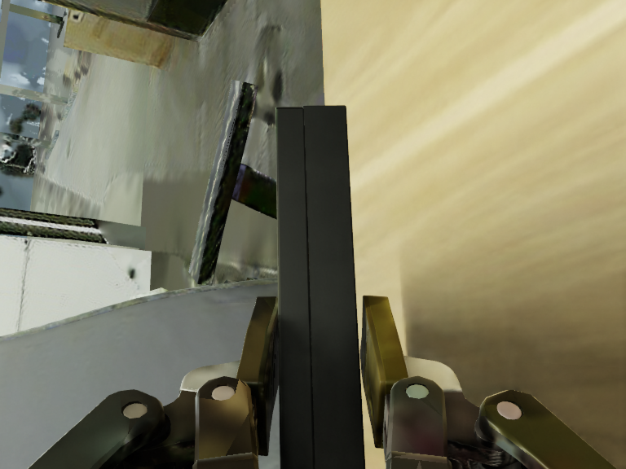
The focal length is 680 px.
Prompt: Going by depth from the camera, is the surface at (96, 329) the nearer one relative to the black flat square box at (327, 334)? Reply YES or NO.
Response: NO.

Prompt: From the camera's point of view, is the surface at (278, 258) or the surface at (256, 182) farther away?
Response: surface at (256, 182)

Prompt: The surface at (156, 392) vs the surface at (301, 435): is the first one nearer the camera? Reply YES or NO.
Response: NO.

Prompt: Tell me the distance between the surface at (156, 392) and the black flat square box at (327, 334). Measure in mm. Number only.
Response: 501

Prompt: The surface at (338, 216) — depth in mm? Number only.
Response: 187

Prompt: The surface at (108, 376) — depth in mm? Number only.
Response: 661

